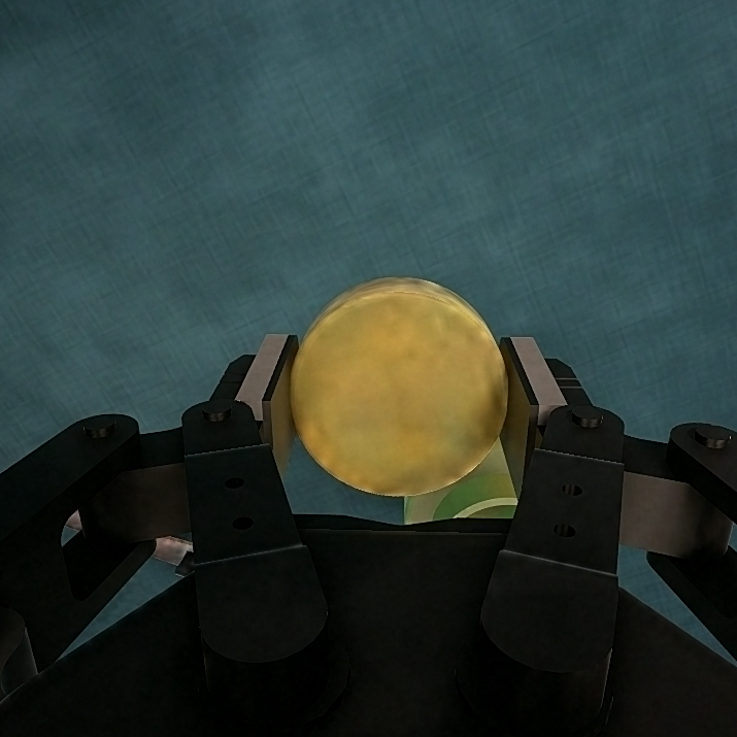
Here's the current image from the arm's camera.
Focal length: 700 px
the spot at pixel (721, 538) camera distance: 112 mm
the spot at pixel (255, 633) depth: 64 mm
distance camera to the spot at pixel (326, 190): 221 mm
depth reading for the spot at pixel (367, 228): 226 mm
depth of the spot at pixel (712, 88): 208 mm
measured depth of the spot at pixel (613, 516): 84 mm
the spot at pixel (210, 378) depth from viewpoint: 248 mm
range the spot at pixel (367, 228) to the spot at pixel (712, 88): 110 mm
